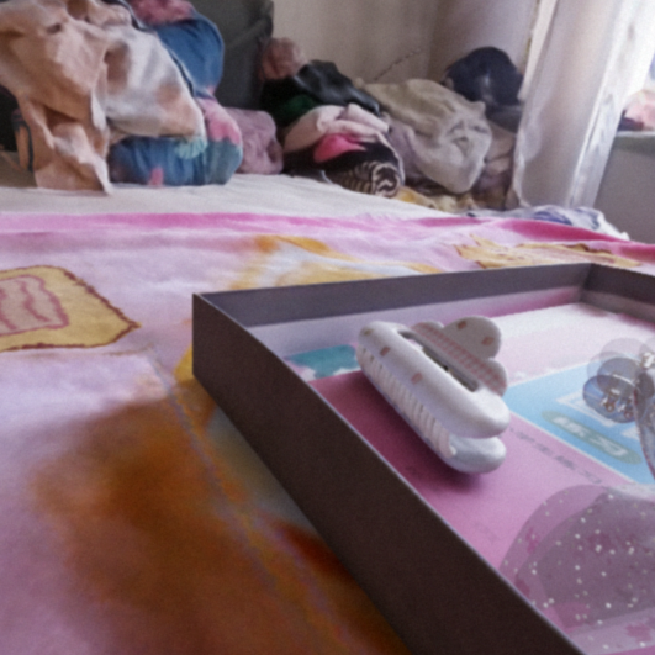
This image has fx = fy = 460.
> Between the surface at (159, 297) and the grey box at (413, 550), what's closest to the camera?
the grey box at (413, 550)
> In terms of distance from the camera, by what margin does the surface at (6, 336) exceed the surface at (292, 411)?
approximately 8.9 centimeters
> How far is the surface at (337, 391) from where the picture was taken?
approximately 18.9 centimeters
